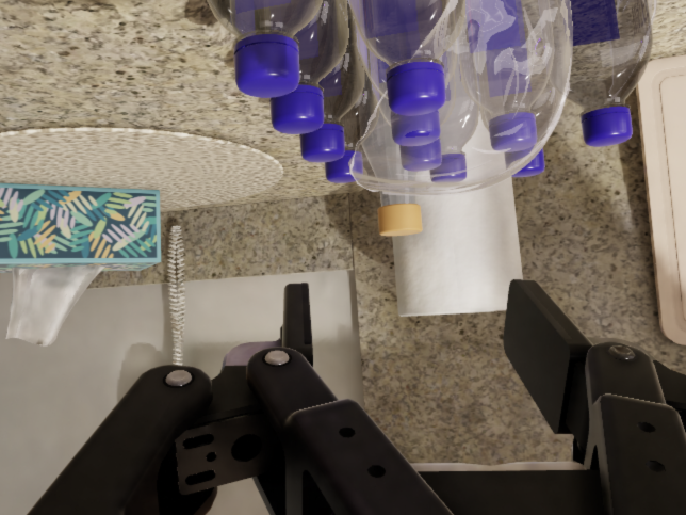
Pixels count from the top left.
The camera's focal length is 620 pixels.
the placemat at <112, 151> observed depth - 57.8 cm
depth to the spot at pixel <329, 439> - 9.2 cm
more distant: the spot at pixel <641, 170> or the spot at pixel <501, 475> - The spot at pixel <641, 170>
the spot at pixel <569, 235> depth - 82.8 cm
